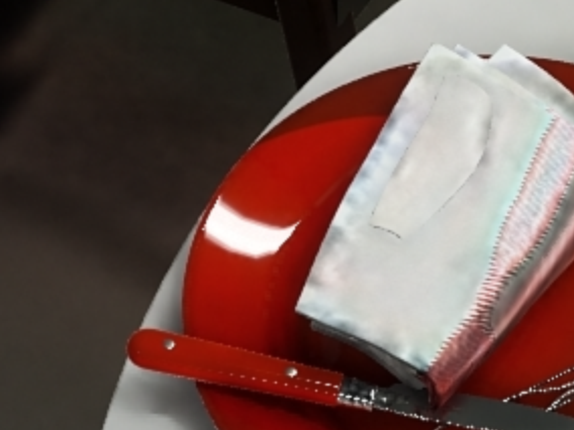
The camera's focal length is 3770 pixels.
Operator: Work out how far the folded napkin located at column 516, row 142 is from the camera's viewpoint.
Robot: The folded napkin located at column 516, row 142 sits about 1.6 m away.
Operator: Identify the one closer to the camera: the surface at column 548, row 249 or the surface at column 172, row 37.
Robot: The surface at column 548, row 249 is the nearer one.
Operator: What depth does the camera see the red handled knife located at column 356, row 394 at?
Robot: It's about 1.5 m away.
